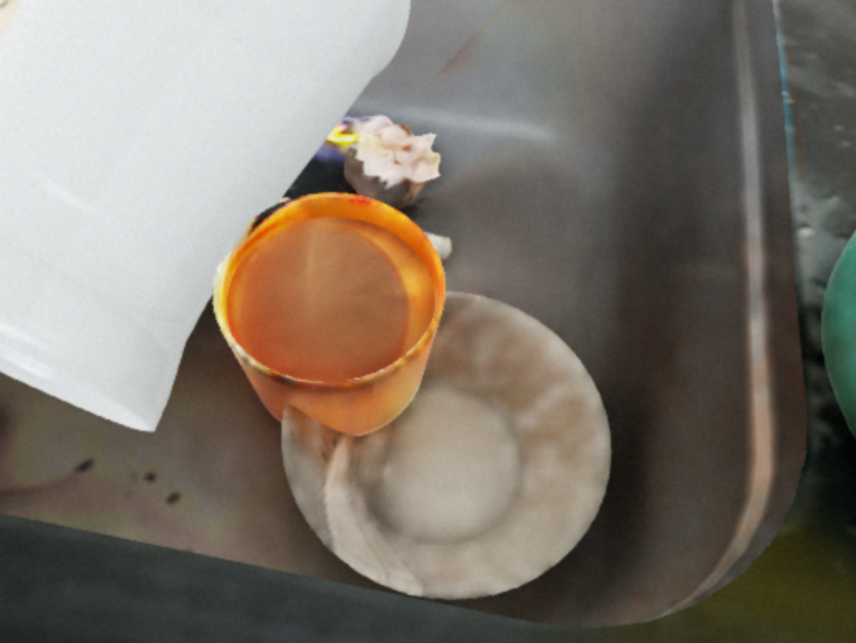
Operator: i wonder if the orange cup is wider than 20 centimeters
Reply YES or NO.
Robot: NO.
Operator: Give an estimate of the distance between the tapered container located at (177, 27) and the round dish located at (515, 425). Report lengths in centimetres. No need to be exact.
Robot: 21
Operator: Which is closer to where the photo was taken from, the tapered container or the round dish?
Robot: tapered container
